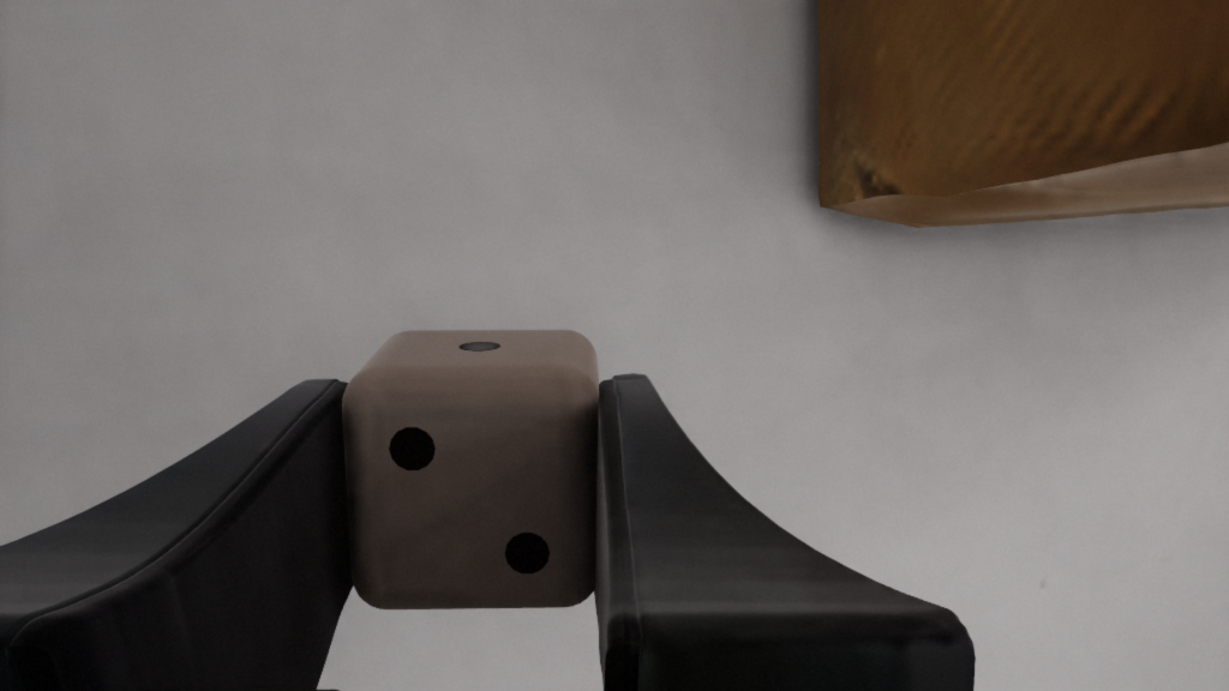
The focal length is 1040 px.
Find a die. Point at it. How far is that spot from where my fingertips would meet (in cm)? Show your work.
Where the fingertips would meet: pixel (481, 448), depth ~ 13.2 cm
Die: pixel (429, 493), depth ~ 11.9 cm
Forward = object depth - fingertip depth = 11.9 - 13.2 = -1.3 cm
Right of the fingertips ~ -0.4 cm
Down from the fingertips ~ 0.4 cm
Distance = sqrt(forward**2 + right**2 + down**2) = sqrt((-1.3)**2 + (-0.4)**2 + 0.4**2) = 1.4 cm
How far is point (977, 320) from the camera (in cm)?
28.1
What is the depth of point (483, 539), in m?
0.12
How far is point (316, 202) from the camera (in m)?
0.23
